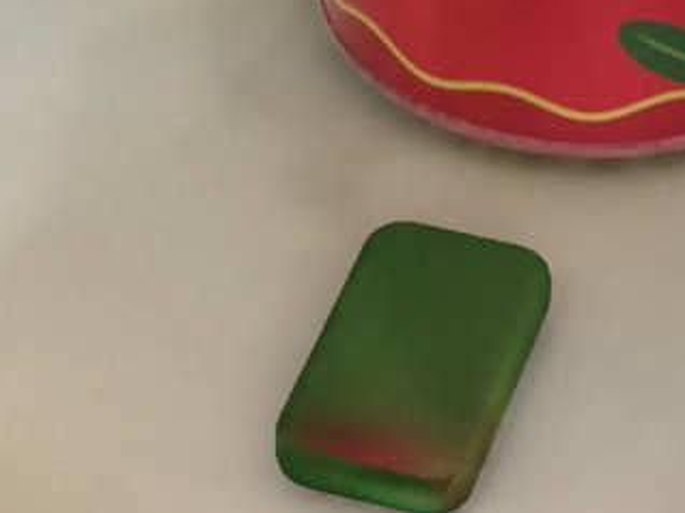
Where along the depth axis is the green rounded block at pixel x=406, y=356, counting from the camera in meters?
0.701 m

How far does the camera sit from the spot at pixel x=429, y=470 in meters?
0.676 m

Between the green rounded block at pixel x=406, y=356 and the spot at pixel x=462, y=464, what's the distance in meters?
0.033 m

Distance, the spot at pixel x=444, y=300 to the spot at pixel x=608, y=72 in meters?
0.077 m

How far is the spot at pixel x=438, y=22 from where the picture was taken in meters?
0.760 m

